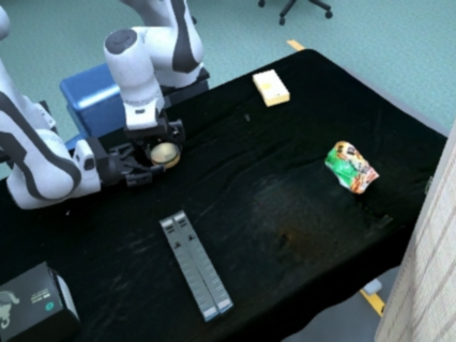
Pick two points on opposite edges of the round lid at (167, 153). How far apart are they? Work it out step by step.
Actual size ≈ 7.3 cm
Edges: (150, 153), (177, 153)
Size in the image = 177 - 150 = 27 px
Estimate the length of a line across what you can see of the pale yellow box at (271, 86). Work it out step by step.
Actual size ≈ 7.8 cm
Edges: (260, 93), (281, 81)
Size in the image = √((281 - 260)² + (93 - 81)²) = 24 px
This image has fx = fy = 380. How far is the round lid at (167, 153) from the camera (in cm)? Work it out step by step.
Distance from the camera = focal length × actual size / size in the image = 380 × 7.3 / 27 = 102.7 cm
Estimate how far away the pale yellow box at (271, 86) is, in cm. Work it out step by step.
Distance from the camera = focal length × actual size / size in the image = 380 × 7.8 / 24 = 123.5 cm
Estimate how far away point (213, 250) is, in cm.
84.6
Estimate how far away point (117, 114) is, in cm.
132.3
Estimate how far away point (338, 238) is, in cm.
83.8
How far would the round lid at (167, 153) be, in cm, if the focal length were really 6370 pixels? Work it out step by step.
Distance from the camera = focal length × actual size / size in the image = 6370 × 7.3 / 27 = 1722.3 cm
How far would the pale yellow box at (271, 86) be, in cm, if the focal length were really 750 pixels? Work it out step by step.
Distance from the camera = focal length × actual size / size in the image = 750 × 7.8 / 24 = 243.8 cm
